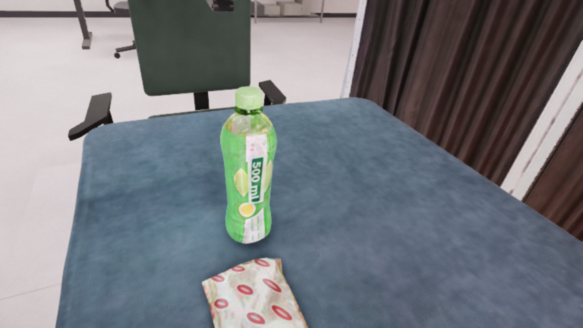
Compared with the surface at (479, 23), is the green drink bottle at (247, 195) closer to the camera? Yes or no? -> Yes.
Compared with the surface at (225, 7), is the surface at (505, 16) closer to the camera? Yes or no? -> No.
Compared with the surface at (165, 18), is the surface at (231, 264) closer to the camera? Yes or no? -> Yes.
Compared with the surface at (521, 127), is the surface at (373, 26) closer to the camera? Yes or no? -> No.
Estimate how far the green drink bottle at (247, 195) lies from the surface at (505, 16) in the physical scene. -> 24.7 inches.
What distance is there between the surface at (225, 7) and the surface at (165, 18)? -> 36.2 inches.
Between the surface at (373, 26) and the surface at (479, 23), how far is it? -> 11.0 inches.
